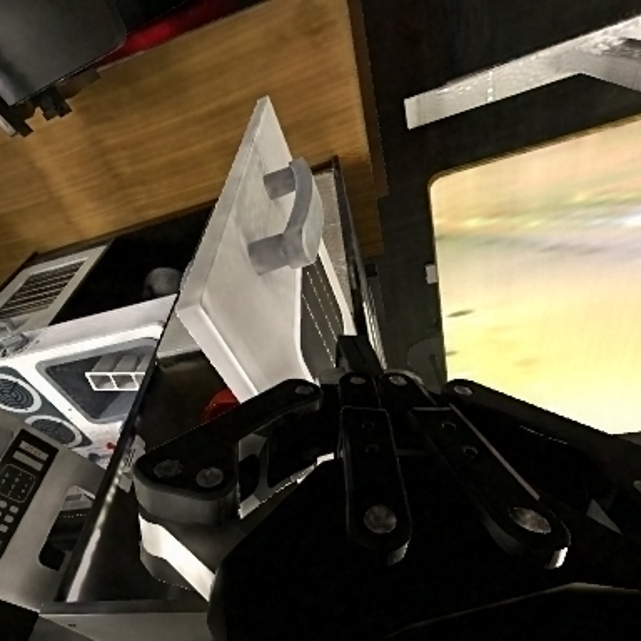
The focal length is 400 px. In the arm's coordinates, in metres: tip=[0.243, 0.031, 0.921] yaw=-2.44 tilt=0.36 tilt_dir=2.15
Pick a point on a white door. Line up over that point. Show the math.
White door: at (251, 254)
Spot straight below the gripper: (314, 58)
Offset right in the image ≈ -0.044 m
Offset up in the image ≈ 0.033 m (as if seen from straight overhead; perspective puts the point's pixel below the landing spot)
Image right, in the arm's axes = (cos(yaw), sin(yaw)) = (cos(-2.44), sin(-2.44)) = (-0.764, -0.645)
Image up, in the arm's axes = (-sin(yaw), cos(yaw)) = (0.645, -0.764)
Move = offset right · image right + offset up · image up = -0.044 · (-0.764, -0.645) + 0.033 · (0.645, -0.764) = (0.055, 0.003) m
Goal = tip + move = (0.243, 0.031) + (0.055, 0.003) = (0.298, 0.034) m
Distance to move = √(0.055² + 0.003²) = 0.055 m
Lined up already (within 0.02 m)? 0.055 ≥ 0.02, so no
